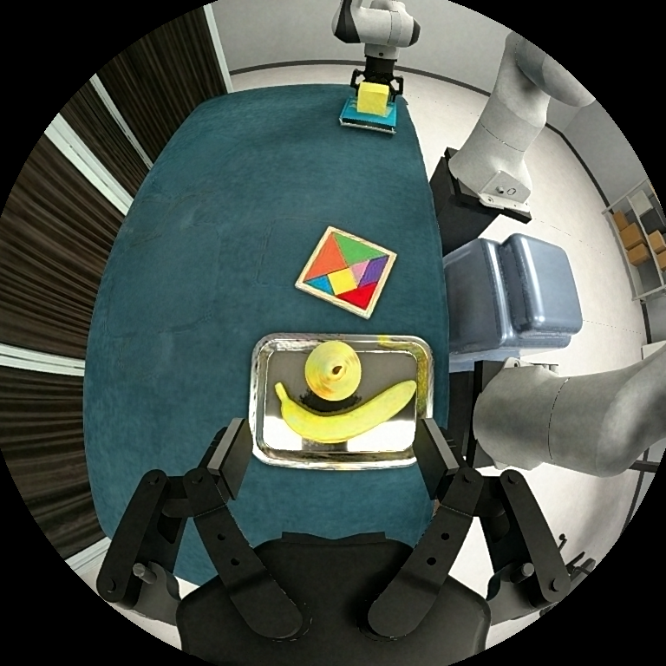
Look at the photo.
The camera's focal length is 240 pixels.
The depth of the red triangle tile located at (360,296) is 13.8 in.
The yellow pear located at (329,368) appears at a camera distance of 9.2 in.
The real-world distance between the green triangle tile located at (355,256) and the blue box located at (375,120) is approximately 16.1 in.
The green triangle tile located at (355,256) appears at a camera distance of 14.3 in.
